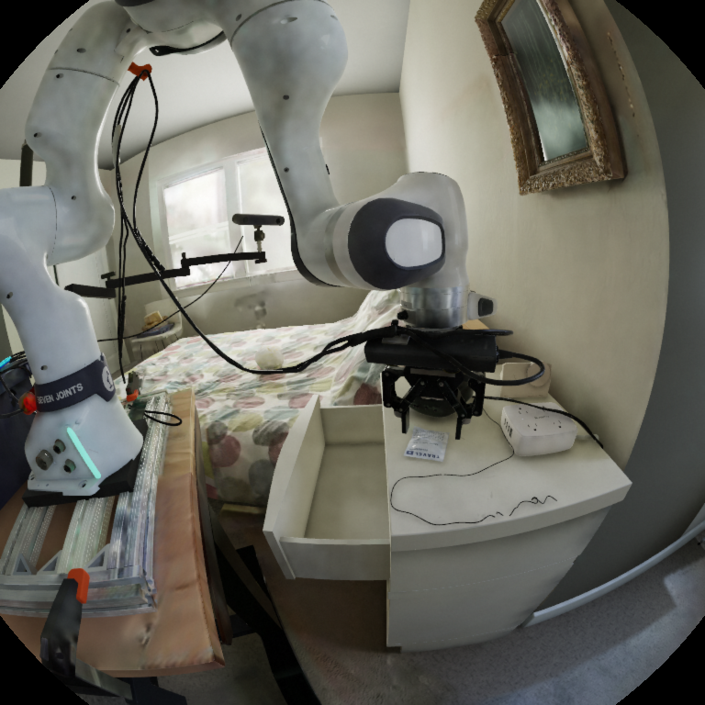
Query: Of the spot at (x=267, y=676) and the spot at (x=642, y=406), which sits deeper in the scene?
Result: the spot at (x=267, y=676)
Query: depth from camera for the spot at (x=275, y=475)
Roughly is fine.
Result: 18 inches
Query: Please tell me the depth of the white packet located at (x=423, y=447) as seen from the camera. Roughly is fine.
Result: 17 inches
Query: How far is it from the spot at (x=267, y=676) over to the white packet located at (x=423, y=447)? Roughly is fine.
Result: 33 inches
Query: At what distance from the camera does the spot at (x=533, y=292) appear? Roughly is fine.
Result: 26 inches
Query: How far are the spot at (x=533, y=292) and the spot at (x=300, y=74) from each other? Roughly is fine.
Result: 27 inches
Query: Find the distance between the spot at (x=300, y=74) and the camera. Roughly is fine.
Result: 7 inches
